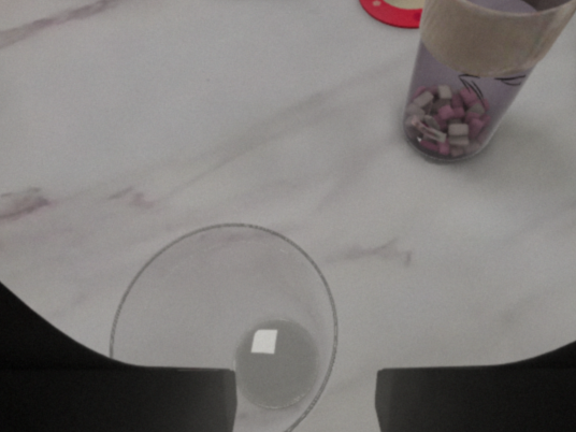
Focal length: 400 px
Operator: Is the smoky clear bottle @ 495,44 farther from the camera than the point at 420,240, or is it the other way around?
(A) the point at 420,240
(B) the smoky clear bottle @ 495,44
Robot: A
Operator: How far is the smoky clear bottle @ 495,44 to the point at 484,268?
(A) 11.0 centimeters
(B) 23.6 centimeters
(C) 7.6 centimeters
(D) 16.1 centimeters
Robot: D
Operator: Estimate the distance that separates the point at 399,358 and the point at 420,240.
(A) 46.2 centimeters
(B) 15.8 centimeters
(C) 27.0 centimeters
(D) 9.3 centimeters
Robot: D
Operator: Of the point at 270,43 and the point at 55,315, which one is farther from the camera?
(A) the point at 270,43
(B) the point at 55,315
Robot: A
Operator: Which is at less depth: the point at 197,389 or the point at 131,180?
(A) the point at 131,180
(B) the point at 197,389
Robot: B
Operator: How far into the scene is the point at 484,268, counting from the camera?
(A) 48.2 centimeters
(B) 30.4 centimeters
Robot: B
Operator: Give me the depth of the point at 399,358.
(A) 48.3 centimeters
(B) 28.4 centimeters
(C) 139.7 centimeters
(D) 82.2 centimeters
Robot: B
Operator: Give the 3D distance separating the point at 131,180 and the point at 55,315.
(A) 7.9 centimeters
(B) 12.8 centimeters
(C) 4.9 centimeters
Robot: B
